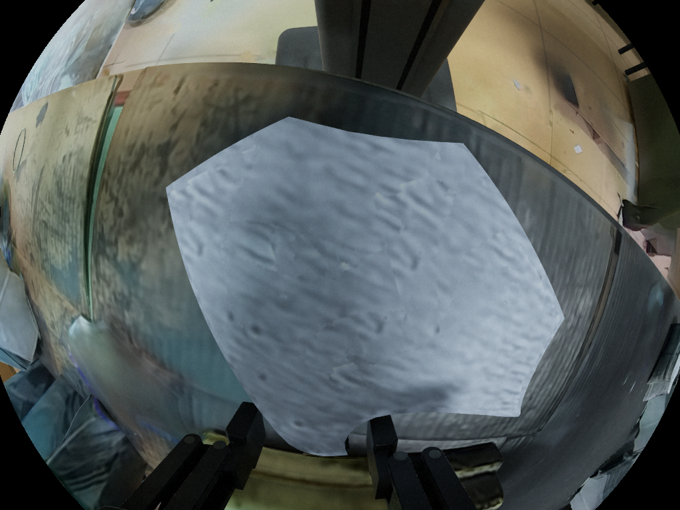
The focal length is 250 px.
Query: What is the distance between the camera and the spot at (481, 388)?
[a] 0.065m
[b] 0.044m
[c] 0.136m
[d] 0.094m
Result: a
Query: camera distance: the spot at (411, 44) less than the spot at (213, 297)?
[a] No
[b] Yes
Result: a
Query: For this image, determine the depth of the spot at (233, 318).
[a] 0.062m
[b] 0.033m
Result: a
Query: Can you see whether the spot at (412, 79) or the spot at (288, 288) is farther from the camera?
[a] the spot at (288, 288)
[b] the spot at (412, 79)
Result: b
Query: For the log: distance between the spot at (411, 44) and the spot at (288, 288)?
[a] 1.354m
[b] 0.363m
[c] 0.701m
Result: b
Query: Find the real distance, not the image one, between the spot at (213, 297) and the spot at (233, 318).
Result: 0.008m.
